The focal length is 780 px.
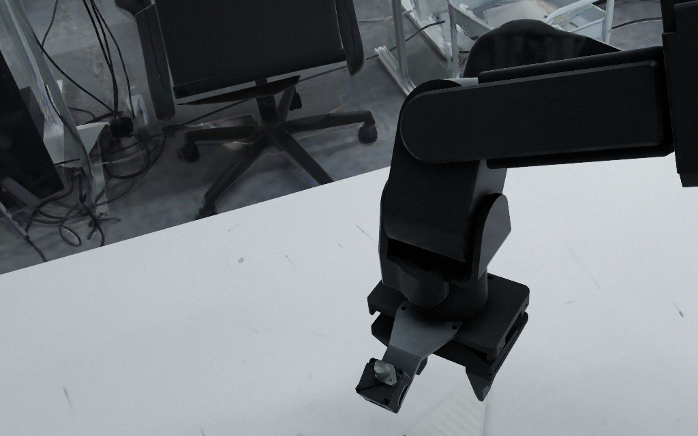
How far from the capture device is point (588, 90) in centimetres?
40.9

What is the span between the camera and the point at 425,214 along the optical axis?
1.592 feet

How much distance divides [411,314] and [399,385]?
0.066 metres

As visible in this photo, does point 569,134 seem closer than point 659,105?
No

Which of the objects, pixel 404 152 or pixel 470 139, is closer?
pixel 470 139

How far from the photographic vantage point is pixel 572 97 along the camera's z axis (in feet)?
1.357

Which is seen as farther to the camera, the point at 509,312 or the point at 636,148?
the point at 509,312

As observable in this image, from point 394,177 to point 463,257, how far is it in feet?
0.219

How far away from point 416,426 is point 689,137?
379 millimetres

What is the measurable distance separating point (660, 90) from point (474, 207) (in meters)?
0.130

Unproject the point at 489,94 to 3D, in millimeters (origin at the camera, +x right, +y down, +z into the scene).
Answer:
(79, -69, 438)

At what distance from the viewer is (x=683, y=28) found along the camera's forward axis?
0.370 meters

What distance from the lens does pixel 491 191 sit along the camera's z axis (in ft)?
1.622

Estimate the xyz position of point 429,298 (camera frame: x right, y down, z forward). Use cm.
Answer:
(5.3, 5.3, 51.7)

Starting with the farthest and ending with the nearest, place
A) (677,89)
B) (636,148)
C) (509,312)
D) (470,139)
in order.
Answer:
1. (509,312)
2. (470,139)
3. (636,148)
4. (677,89)

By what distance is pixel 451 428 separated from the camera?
66.8 centimetres

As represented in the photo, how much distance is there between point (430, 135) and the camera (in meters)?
0.461

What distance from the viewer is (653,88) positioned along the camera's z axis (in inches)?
15.42

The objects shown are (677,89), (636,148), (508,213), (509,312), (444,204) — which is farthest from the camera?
(509,312)

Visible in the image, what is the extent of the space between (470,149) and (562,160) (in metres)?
0.052

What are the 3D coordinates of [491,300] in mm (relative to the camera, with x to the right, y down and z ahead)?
(101, 59, 552)

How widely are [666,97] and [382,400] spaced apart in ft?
0.802

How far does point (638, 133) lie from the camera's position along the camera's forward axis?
39.9cm
